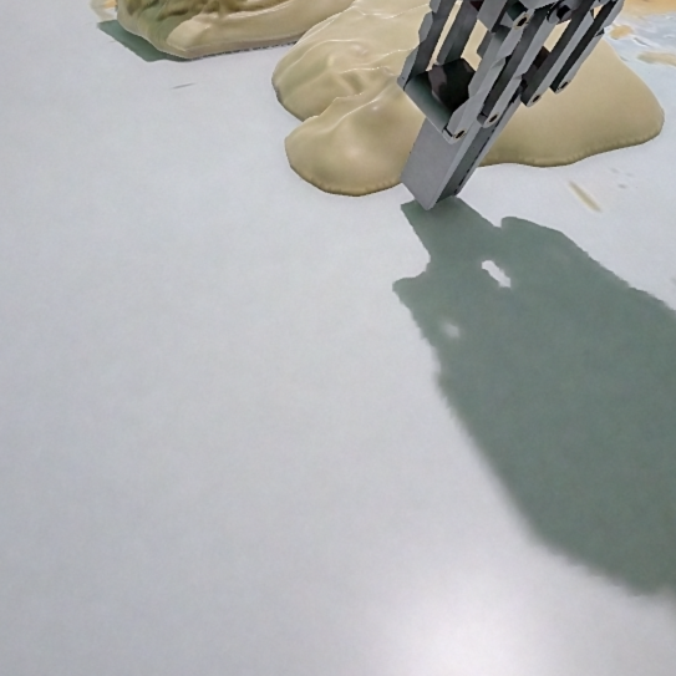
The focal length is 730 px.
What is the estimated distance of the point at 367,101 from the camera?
37.7 cm

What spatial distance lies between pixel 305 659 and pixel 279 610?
0.01 metres

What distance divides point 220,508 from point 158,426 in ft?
0.14

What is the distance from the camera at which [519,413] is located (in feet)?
0.77

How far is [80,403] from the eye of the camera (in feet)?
0.85

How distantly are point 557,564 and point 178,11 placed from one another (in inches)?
18.16

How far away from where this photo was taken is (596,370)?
0.807 feet

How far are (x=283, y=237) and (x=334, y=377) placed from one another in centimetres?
9.3

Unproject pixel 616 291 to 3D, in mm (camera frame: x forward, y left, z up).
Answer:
(276, -109, 18)

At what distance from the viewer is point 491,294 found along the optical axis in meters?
0.28

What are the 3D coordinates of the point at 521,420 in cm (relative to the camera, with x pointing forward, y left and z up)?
(23.3, -5.9, -2.6)

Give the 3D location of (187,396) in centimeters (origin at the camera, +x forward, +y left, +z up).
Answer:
(25.6, 4.9, -1.9)

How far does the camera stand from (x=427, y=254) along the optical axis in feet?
1.00

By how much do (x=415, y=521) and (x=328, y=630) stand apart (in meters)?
0.04

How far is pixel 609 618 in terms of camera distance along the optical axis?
0.18 m

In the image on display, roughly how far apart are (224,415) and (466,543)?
0.294ft

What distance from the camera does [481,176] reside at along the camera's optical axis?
1.157 feet

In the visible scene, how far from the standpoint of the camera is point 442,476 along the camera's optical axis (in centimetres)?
22.0
